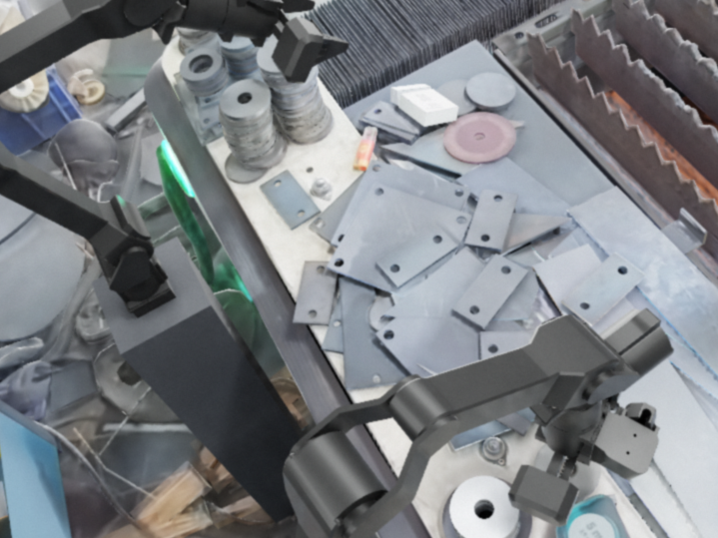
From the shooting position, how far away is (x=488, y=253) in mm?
1174

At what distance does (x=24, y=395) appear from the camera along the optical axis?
209.6cm

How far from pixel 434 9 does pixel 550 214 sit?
1.538ft

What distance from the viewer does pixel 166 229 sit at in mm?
2396

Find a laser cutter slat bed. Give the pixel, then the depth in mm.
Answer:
[681,126], 1306 mm

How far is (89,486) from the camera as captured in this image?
2.027m

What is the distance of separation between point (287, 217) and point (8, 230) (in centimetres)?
140.6

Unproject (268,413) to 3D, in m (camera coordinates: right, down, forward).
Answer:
(-0.156, 0.248, 1.524)

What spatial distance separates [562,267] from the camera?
1.146 metres

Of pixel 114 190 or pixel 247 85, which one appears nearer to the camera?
pixel 247 85

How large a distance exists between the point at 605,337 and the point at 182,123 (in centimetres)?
88.1

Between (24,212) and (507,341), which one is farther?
(24,212)

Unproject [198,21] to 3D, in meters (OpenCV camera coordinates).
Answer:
(-0.170, -0.261, 0.939)

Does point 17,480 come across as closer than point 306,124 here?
No

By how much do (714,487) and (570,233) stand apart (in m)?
0.376

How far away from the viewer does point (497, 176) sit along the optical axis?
4.143ft

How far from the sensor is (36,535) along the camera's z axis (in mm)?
1799

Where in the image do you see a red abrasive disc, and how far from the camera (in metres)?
(461, 151), 1.291 metres

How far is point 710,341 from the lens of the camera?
3.499 feet
